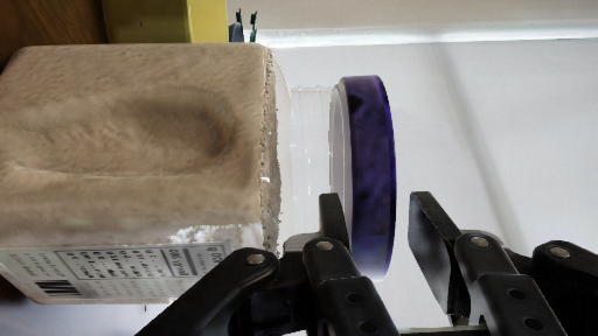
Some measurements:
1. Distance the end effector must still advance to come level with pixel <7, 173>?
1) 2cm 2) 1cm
2
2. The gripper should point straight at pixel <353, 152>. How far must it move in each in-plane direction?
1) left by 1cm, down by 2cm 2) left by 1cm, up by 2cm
2
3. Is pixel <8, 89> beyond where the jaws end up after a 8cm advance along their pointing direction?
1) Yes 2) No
2
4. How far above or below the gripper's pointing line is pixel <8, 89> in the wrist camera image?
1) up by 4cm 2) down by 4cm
1
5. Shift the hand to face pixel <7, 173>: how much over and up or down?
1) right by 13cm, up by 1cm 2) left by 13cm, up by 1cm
2
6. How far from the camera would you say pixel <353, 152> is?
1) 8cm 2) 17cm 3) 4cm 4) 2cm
2
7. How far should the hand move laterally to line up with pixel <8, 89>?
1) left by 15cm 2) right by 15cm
1
